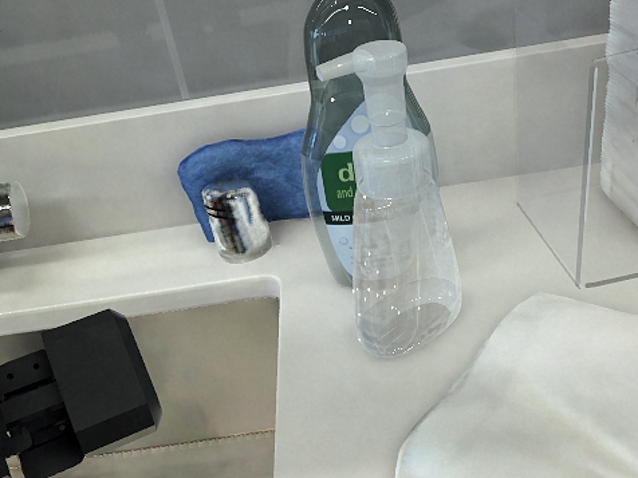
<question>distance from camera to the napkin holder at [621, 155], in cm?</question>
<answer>43.4 centimeters</answer>
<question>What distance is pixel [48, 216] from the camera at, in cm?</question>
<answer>62.4 centimeters</answer>
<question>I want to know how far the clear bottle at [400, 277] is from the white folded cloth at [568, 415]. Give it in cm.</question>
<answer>11.5 centimeters</answer>
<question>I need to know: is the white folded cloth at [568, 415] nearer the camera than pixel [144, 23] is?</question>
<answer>Yes</answer>
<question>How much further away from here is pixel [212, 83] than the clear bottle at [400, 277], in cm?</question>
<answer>15.7 centimeters</answer>
